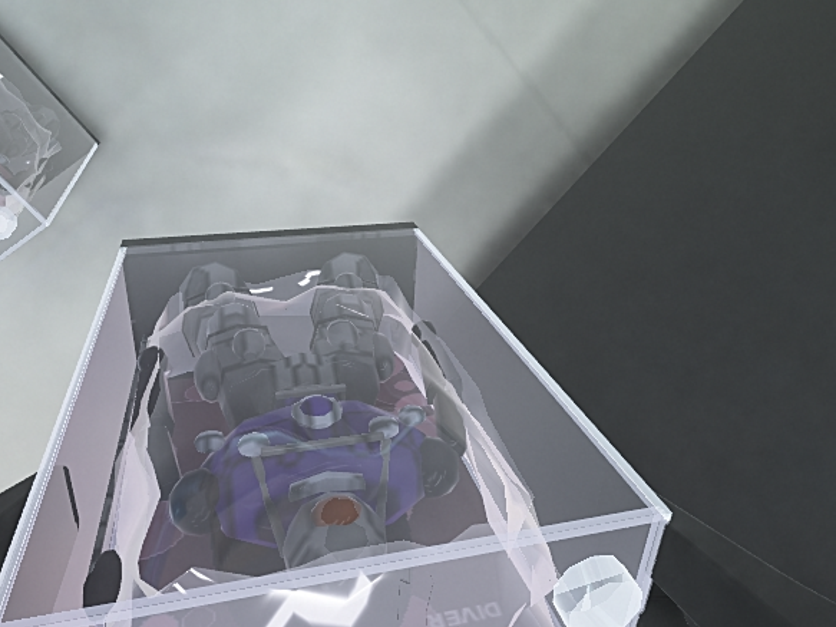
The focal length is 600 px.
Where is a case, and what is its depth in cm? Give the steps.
Pixel: (376, 590)
Edge pixels: (16, 532), (653, 492)
Span in the image = √((653 − 16)² + (532 − 492)²) = 638 px
Real span ≈ 8.4 cm
Distance = focal length × real span ÷ span in the image = 600 × 8.4 ÷ 638 = 7.9 cm
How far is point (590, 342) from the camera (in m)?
0.262
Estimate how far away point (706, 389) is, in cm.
21.3
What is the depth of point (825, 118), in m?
0.237
